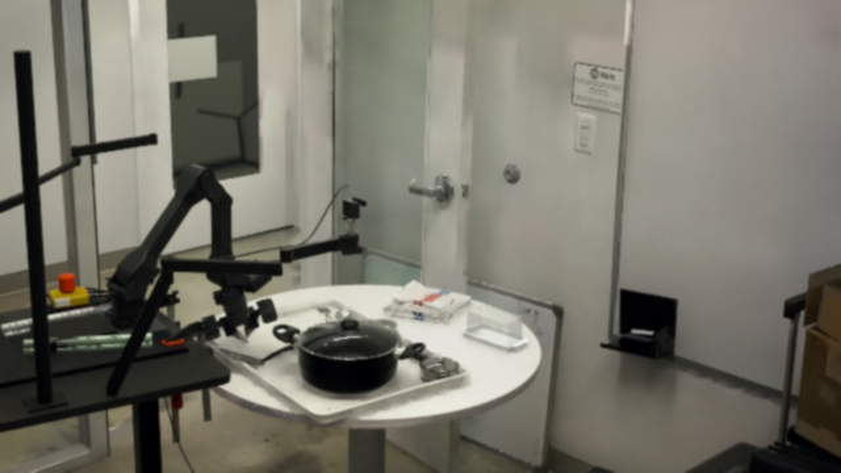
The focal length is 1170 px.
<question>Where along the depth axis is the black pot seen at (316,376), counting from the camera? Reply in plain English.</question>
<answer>The camera is 9.0 ft from the black pot seen at (316,376).</answer>
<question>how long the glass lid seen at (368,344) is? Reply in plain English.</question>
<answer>Roughly 0.8 ft.</answer>
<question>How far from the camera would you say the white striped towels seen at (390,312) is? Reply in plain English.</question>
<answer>Somewhere near 10.8 ft.</answer>
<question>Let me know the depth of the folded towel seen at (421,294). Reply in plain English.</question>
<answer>Approximately 10.9 ft.</answer>
